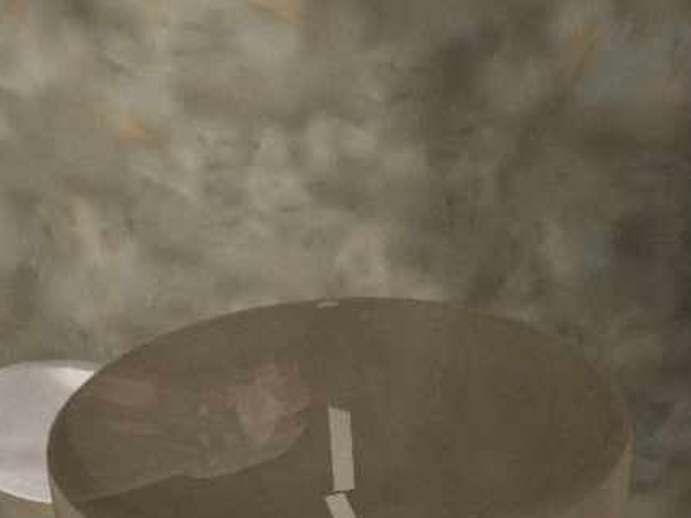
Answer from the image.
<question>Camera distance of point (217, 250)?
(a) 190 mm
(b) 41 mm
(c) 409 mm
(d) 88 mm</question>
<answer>(c) 409 mm</answer>
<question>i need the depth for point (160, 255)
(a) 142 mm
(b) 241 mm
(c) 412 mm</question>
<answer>(c) 412 mm</answer>
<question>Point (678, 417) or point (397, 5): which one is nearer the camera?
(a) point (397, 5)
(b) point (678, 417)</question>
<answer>(a) point (397, 5)</answer>
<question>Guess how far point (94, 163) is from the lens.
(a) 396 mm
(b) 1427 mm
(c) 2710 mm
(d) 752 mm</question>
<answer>(a) 396 mm</answer>
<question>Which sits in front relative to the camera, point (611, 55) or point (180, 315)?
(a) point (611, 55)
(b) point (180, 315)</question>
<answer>(a) point (611, 55)</answer>
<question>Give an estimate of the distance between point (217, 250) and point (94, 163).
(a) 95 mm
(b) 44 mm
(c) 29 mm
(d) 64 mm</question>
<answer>(d) 64 mm</answer>
